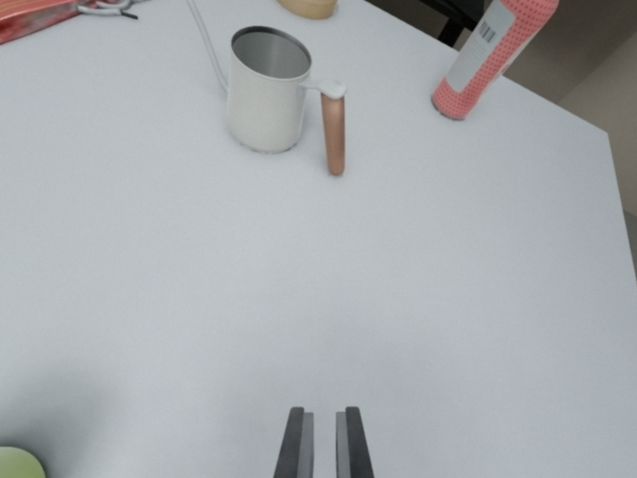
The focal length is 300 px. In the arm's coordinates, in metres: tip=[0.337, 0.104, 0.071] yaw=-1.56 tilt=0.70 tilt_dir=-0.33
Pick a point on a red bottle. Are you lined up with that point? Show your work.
Red bottle: pixel (470, 73)
Where the gripper would land if lowered straight down: (274, 415)
Gap right in the image ≈ 0.212 m
Gap up in the image ≈ 0.381 m
Image right, in the arm's axes = (cos(yaw), sin(yaw)) = (cos(-1.56), sin(-1.56)) = (0.011, -1.000)
Image up, in the arm's axes = (-sin(yaw), cos(yaw)) = (1.000, 0.011)
Move = gap right × image right + gap up × image up = 0.212 × (0.011, -1.000) + 0.381 × (1.000, 0.011) = (0.383, -0.208) m
Target = tip + move = (0.337, 0.104) + (0.383, -0.208) = (0.720, -0.104) m
Distance to move = √(0.383² + (-0.208)²) = 0.436 m
Lined up (within 0.02 m)? 0.436 ≥ 0.02, so no
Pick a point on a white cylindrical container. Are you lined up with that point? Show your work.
White cylindrical container: pixel (287, 62)
Where the gripper would land if lowered straight down: (274, 415)
Gap right in the image ≈ -0.019 m (as if seen from straight overhead; perspective puts the point's pixel right of the landing spot)
Gap up in the image ≈ 0.315 m
Image right, in the arm's axes = (cos(yaw), sin(yaw)) = (cos(-1.56), sin(-1.56)) = (0.011, -1.000)
Image up, in the arm's axes = (-sin(yaw), cos(yaw)) = (1.000, 0.011)
Move = gap right × image right + gap up × image up = -0.019 × (0.011, -1.000) + 0.315 × (1.000, 0.011) = (0.315, 0.022) m
Target = tip + move = (0.337, 0.104) + (0.315, 0.022) = (0.652, 0.126) m
Distance to move = √(0.315² + 0.022²) = 0.316 m
Lined up (within 0.02 m)? 0.316 ≥ 0.02, so no
